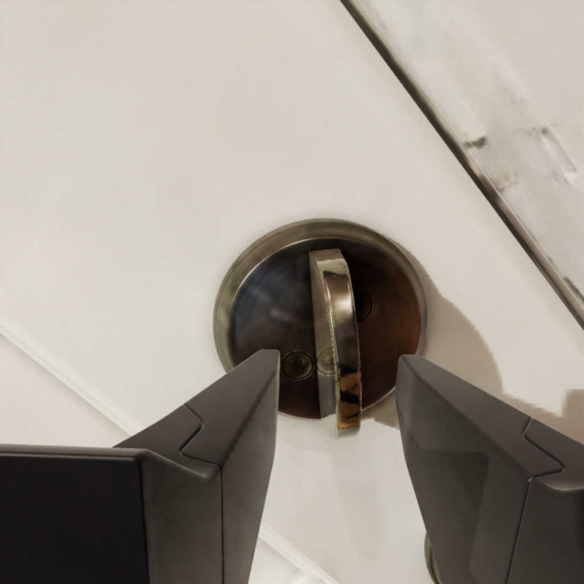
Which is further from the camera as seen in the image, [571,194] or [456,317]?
[456,317]

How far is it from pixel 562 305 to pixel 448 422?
10.5cm

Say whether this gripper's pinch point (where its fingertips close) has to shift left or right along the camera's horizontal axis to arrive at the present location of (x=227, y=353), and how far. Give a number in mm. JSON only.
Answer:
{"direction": "left", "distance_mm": 28}

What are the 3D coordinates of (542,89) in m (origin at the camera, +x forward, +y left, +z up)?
(0.122, -0.059, 0.048)

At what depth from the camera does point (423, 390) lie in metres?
0.090

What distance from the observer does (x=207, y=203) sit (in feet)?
0.463

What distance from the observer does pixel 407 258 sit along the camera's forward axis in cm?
14.9

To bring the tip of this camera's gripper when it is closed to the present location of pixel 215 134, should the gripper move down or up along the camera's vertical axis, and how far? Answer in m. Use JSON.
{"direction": "up", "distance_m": 0.059}

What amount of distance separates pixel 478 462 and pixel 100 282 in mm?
110

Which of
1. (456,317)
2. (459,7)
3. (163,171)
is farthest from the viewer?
(456,317)

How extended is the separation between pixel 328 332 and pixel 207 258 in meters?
0.044

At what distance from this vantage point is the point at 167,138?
0.441 ft

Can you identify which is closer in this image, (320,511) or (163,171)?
(163,171)

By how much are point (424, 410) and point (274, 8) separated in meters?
0.102

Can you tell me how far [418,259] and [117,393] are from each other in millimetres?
97

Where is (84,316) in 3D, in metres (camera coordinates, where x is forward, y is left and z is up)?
(0.146, 0.058, -0.007)

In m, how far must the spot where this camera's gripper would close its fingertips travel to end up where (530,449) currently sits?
0.050

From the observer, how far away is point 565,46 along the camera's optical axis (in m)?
0.120

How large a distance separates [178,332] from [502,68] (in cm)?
10.8

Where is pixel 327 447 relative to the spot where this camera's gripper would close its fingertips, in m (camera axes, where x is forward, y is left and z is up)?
(0.059, -0.002, -0.033)

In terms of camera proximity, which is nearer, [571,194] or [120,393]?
[571,194]

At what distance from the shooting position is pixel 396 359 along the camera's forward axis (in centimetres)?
15.2

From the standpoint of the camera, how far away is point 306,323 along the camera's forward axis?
0.144m

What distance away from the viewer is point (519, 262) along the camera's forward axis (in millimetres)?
157

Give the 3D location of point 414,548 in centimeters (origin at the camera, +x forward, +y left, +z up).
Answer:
(18.7, -4.4, -9.2)

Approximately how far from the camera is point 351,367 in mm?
119

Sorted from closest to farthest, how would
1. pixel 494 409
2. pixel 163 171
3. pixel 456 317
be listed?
pixel 494 409 < pixel 163 171 < pixel 456 317
